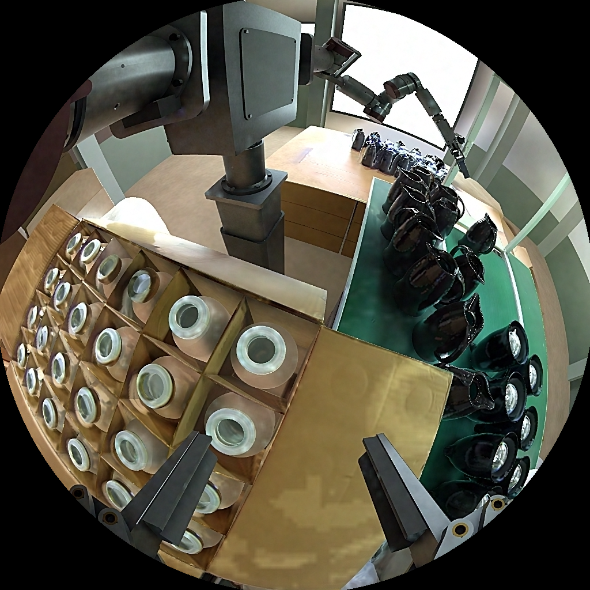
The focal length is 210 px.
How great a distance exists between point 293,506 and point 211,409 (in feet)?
0.531

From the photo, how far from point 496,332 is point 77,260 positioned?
1082mm

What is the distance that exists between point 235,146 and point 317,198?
1035 millimetres

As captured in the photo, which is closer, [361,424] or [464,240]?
[361,424]

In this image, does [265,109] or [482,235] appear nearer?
[265,109]

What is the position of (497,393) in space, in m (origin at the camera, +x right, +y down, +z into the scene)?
(0.485, 0.235, 0.281)

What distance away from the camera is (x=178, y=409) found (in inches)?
8.40

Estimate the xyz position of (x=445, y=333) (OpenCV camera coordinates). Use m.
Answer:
(0.340, 0.088, 0.374)

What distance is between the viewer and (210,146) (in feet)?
0.870

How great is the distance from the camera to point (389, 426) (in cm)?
19.8

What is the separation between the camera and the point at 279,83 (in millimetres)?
244

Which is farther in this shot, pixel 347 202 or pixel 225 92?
pixel 347 202

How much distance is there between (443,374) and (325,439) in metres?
0.186

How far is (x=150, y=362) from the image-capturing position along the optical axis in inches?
9.87

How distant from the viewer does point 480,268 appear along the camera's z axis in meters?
0.414

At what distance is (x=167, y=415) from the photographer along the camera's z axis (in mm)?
211

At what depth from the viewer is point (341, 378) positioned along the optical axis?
0.708ft
